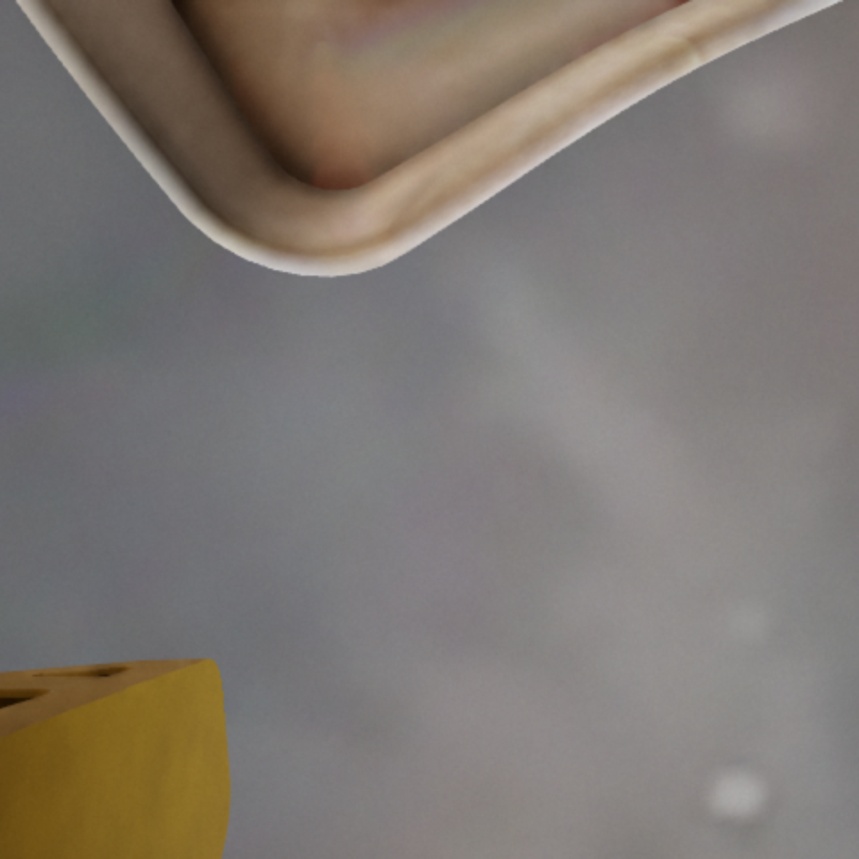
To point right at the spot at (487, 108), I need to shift 11mm left and 45mm up.
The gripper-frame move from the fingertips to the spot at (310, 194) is 37mm left, 33mm up and 93mm forward.
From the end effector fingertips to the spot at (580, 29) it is 105mm.
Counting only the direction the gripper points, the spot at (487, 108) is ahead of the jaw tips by 91mm.
